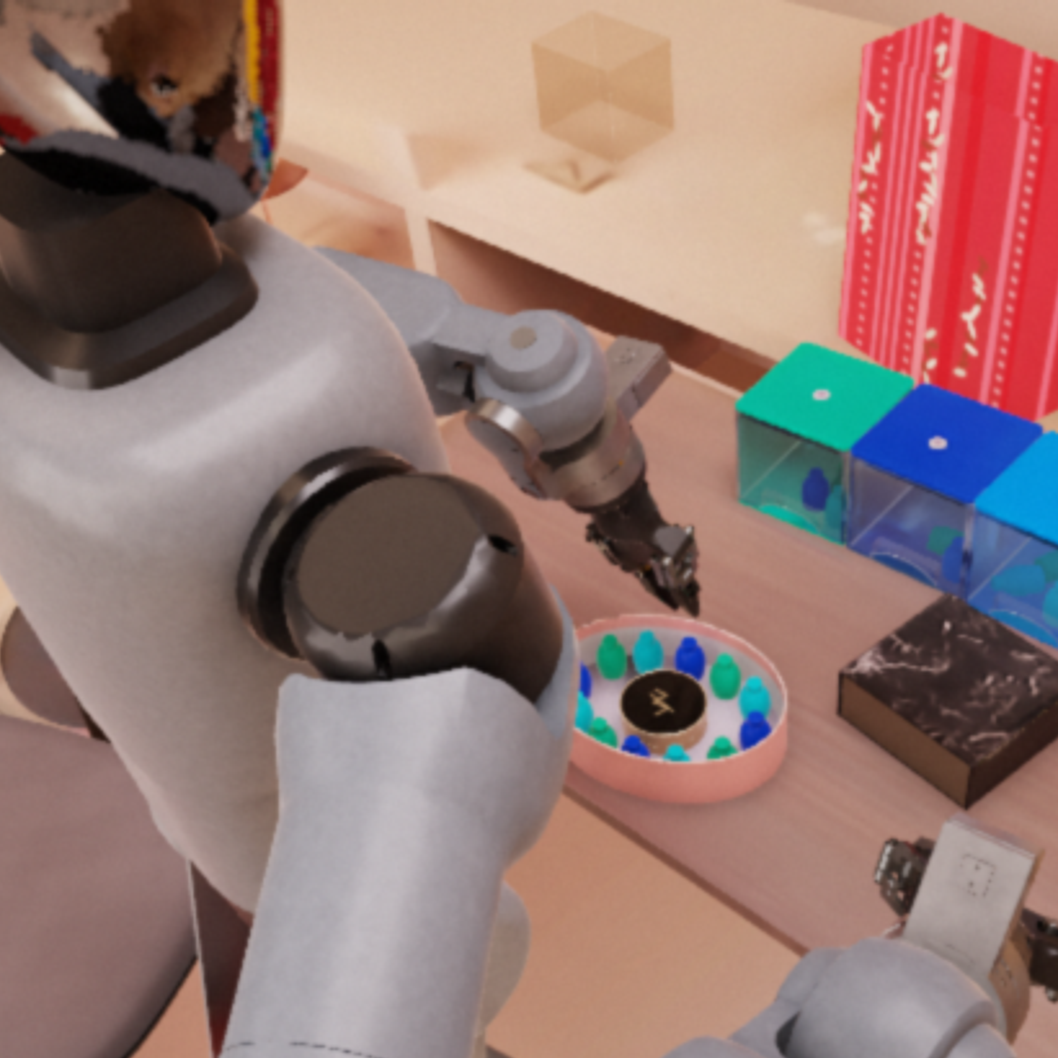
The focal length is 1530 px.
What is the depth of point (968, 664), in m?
1.224
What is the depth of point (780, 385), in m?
1.420
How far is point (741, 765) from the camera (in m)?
1.212
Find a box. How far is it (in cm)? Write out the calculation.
Position in the image: (938, 669)
Edges: (882, 637), (1037, 753)
Size in pixels = sqrt((1037 - 882)^2 + (753 - 637)^2) = 194 px
Actual size ≈ 14.7 cm
Depth = focal length * actual size / size in pixels = 1530 * 14.7 / 194 = 115.9 cm
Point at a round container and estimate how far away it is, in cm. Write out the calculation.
Position in the image: (659, 713)
Edges: (622, 717), (706, 706)
Size in pixels = sqrt((706 - 622)^2 + (717 - 706)^2) = 85 px
Actual size ≈ 7.0 cm
Depth = focal length * actual size / size in pixels = 1530 * 7.0 / 85 = 126.0 cm
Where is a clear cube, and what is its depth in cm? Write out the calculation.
Position in the image: (623, 91)
Edges: (537, 91), (670, 83)
Size in pixels = sqrt((670 - 537)^2 + (91 - 83)^2) = 133 px
Actual size ≈ 16.6 cm
Depth = focal length * actual size / size in pixels = 1530 * 16.6 / 133 = 191.0 cm
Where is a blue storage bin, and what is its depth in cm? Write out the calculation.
Position in the image: (943, 460)
Edges: (885, 565), (967, 397)
Size in pixels = sqrt((967 - 885)^2 + (565 - 397)^2) = 187 px
Actual size ≈ 16.6 cm
Depth = focal length * actual size / size in pixels = 1530 * 16.6 / 187 = 135.8 cm
